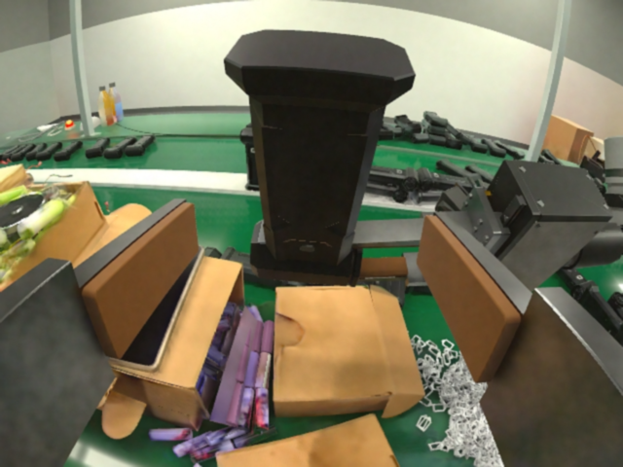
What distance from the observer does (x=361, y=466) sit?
235 millimetres

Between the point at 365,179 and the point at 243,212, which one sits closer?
the point at 365,179

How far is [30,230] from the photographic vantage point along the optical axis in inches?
7.02

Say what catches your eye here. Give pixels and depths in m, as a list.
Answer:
- open cardboard box [206,291]: 0.312 m
- purple battery [177,436]: 0.276 m
- purple batteries [255,378]: 0.331 m

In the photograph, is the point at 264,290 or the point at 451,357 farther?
the point at 264,290

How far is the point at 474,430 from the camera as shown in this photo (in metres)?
0.288

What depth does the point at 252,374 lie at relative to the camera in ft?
1.110

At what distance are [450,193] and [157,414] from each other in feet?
1.210

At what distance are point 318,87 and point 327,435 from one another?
29.5 cm

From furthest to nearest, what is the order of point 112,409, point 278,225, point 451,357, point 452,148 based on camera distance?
point 452,148, point 451,357, point 112,409, point 278,225

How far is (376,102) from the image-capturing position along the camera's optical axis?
0.093 m

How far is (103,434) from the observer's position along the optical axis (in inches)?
10.43

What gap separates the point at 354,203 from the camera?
0.470 feet

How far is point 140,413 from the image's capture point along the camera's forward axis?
25.7cm

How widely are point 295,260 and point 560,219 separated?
0.162 meters

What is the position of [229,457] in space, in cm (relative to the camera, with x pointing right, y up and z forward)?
(-7.6, -20.7, 23.4)

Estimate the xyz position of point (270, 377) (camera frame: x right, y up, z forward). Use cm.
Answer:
(-5.2, -18.0, 36.7)

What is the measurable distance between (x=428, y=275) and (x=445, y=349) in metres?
0.395
